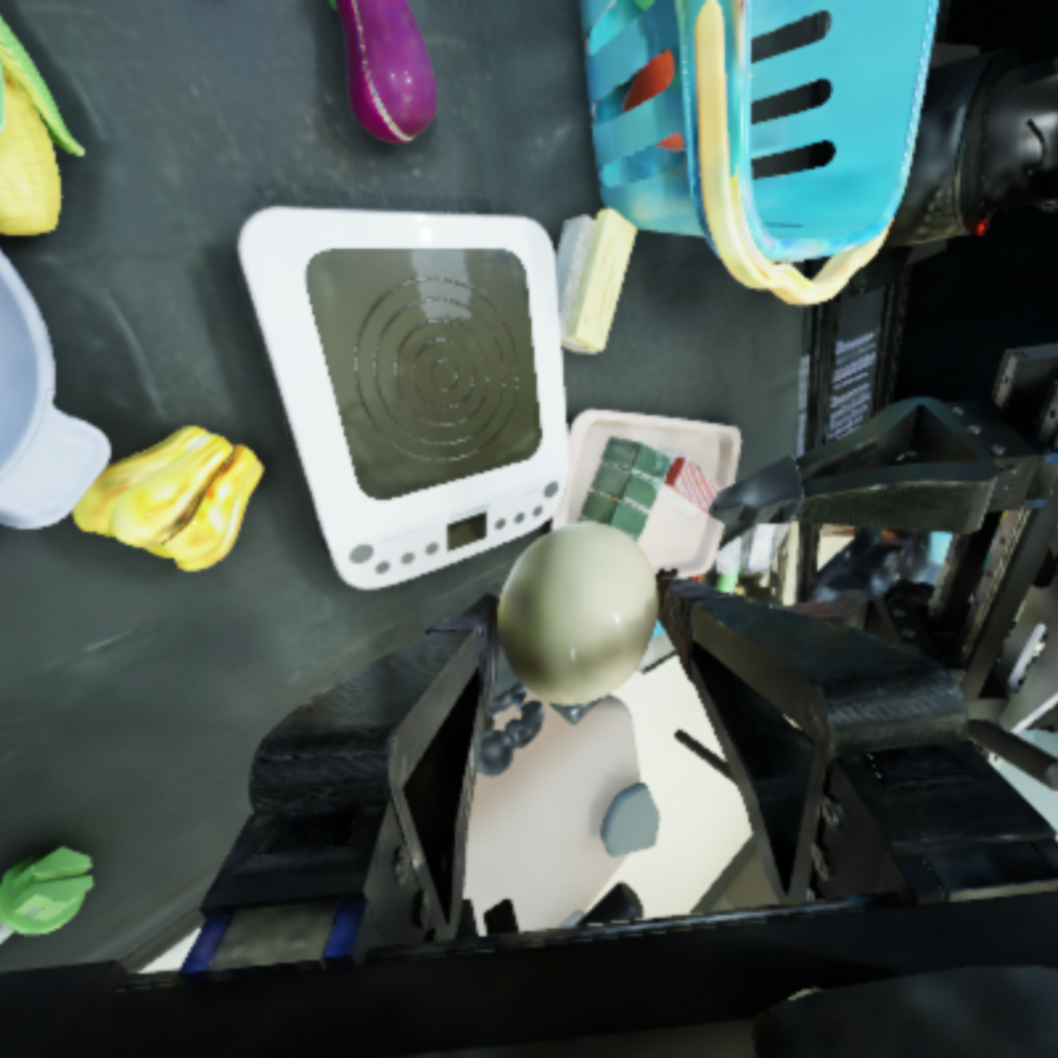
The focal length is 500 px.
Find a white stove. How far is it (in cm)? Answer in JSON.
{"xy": [429, 440], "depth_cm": 26.2}
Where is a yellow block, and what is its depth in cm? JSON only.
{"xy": [612, 231], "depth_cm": 29.7}
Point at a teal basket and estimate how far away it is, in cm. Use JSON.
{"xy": [884, 38], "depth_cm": 28.5}
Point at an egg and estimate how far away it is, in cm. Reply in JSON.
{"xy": [559, 630], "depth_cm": 11.5}
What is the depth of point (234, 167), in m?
0.209
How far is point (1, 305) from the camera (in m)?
0.168
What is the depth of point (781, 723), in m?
0.109
